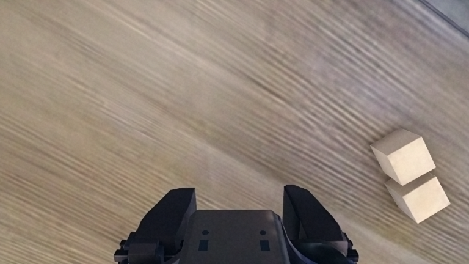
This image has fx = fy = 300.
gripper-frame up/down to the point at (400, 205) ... down: 2 in
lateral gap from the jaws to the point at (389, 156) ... right: 5 in
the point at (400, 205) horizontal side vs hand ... right
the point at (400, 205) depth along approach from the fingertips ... 3 in
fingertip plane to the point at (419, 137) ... 3 in
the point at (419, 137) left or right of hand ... right
